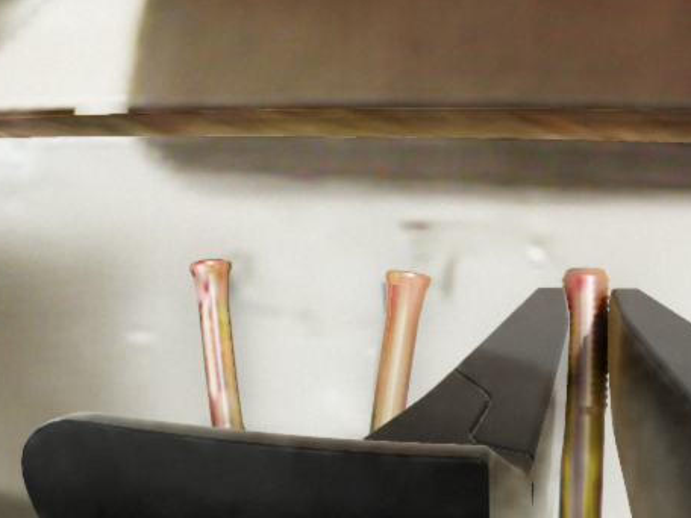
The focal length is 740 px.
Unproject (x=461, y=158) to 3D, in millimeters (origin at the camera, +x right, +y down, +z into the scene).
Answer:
(24, -21, 150)

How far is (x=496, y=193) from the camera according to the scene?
0.147 metres

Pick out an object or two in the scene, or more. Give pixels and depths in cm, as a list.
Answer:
- stud (209, 294): 14.9 cm

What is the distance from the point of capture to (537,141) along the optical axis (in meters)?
0.147

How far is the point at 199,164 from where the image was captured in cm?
16.3

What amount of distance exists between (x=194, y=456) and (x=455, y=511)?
0.54 inches

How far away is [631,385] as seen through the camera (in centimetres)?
8.4

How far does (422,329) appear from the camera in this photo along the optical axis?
0.480ft

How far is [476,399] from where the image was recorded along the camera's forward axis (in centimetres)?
6.8

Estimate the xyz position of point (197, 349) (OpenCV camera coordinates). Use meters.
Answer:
(-0.032, 0.019, 0.156)

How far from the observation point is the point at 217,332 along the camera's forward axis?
148mm

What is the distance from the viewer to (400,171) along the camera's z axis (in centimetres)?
15.3
